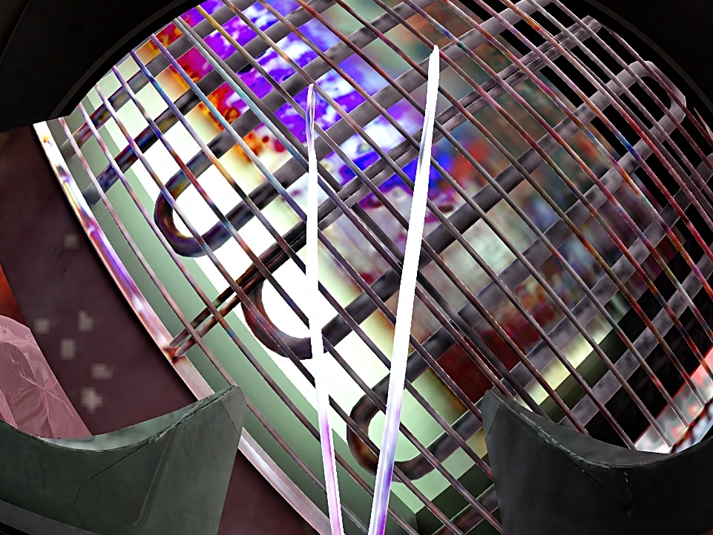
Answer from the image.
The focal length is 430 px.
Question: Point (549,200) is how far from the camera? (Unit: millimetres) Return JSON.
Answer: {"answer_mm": 208}

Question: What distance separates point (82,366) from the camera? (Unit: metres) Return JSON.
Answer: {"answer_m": 0.219}

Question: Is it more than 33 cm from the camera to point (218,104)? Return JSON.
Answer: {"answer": true}

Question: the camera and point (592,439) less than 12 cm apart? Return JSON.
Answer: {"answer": true}

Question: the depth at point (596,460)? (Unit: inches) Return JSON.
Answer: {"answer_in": 2.6}

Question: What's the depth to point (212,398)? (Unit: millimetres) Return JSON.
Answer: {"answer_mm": 127}

